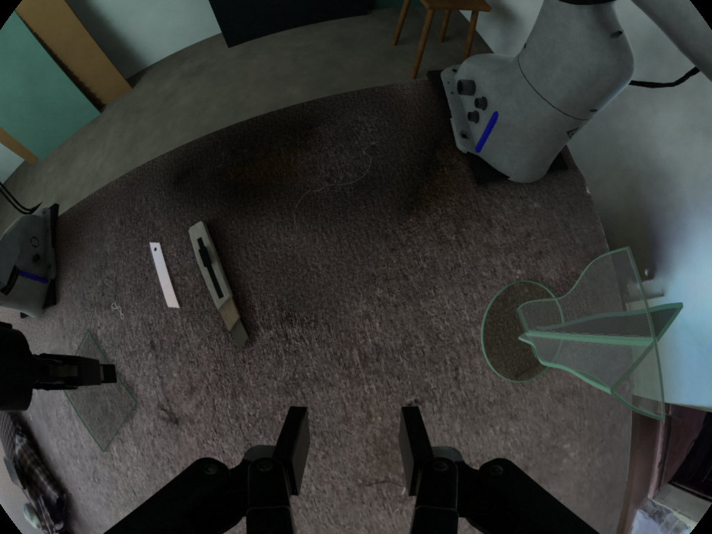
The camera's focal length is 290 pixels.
Between the clear green glass structure near (585, 342) and the white strip near (167, 293), the one that lies farther from the camera is the white strip.
By my estimate, the utility knife near (204, 240) is 13 inches from the camera.
Between the spot at pixel (320, 30) and the spot at pixel (51, 261), the one that comes first in depth is the spot at pixel (51, 261).
Going straight from the white strip near (167, 293) to the spot at pixel (256, 495) covers 14 inches.
The depth of the spot at pixel (598, 66) is 6 inches.
Comparing the spot at pixel (332, 78) with the spot at pixel (587, 260), the object at greater depth is the spot at pixel (332, 78).
